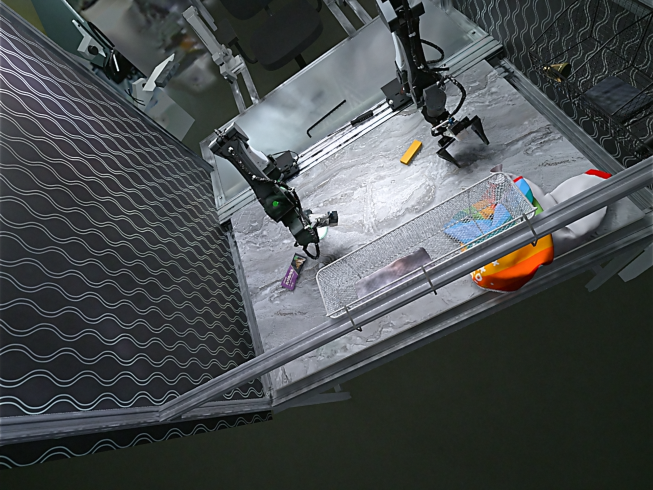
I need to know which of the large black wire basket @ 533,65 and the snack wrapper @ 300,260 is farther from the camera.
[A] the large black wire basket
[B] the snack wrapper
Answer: B
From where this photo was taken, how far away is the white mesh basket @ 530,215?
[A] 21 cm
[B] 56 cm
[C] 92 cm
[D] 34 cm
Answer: B
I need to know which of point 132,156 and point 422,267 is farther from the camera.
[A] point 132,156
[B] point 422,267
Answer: A
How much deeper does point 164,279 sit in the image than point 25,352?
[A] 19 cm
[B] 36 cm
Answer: B
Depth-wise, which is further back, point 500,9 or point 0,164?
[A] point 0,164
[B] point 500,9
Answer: B
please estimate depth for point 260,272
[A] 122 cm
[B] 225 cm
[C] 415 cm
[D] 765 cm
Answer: A
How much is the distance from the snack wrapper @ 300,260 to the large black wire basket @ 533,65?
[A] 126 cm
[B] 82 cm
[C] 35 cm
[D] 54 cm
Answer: B
